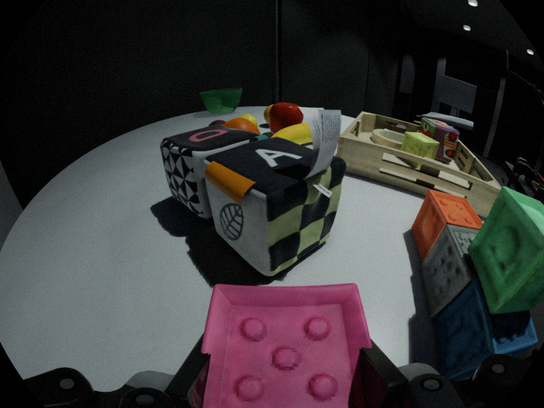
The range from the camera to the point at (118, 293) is 13.3 centimeters.
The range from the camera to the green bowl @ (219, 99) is 60.3 centimeters.
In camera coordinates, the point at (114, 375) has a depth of 7.8 centimeters.
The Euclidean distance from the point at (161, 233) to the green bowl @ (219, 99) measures 55.1 centimeters.
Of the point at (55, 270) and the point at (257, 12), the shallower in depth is the point at (55, 270).
